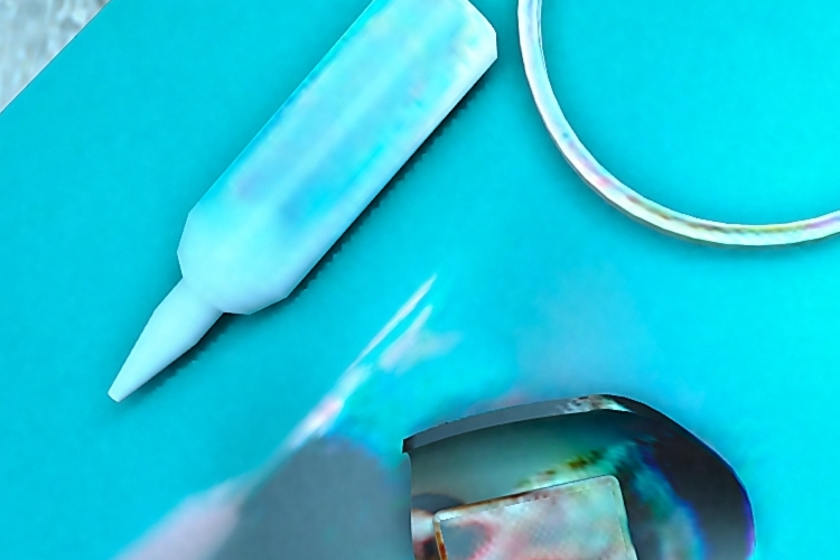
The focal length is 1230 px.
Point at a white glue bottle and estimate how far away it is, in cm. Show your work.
Pixel: (287, 165)
Edges: (238, 154), (337, 240)
Span in pixels = sqrt((337 - 238)**2 + (240 - 154)**2) = 131 px
True span ~ 2.4 cm
Depth = focal length * true span / span in pixels = 1230 * 2.4 / 131 = 22.5 cm
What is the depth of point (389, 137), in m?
0.22
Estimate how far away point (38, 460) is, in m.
0.25
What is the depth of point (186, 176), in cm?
24.7
